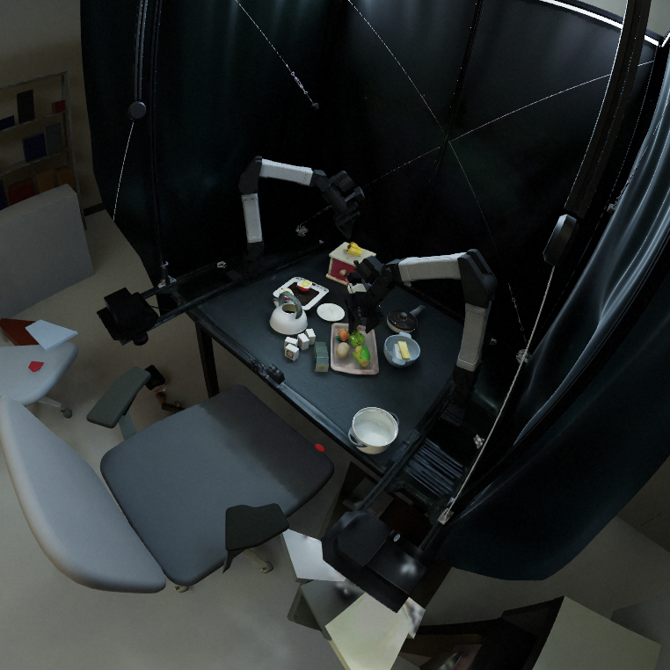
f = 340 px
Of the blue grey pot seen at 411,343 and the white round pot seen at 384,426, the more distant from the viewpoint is the blue grey pot.
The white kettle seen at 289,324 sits 106.6 centimetres from the camera.
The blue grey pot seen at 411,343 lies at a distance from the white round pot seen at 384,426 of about 33.3 centimetres.
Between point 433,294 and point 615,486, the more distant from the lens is point 433,294.
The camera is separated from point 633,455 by 24.3 centimetres.
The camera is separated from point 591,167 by 20.1 centimetres.
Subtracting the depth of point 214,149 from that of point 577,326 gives -29.2 centimetres.
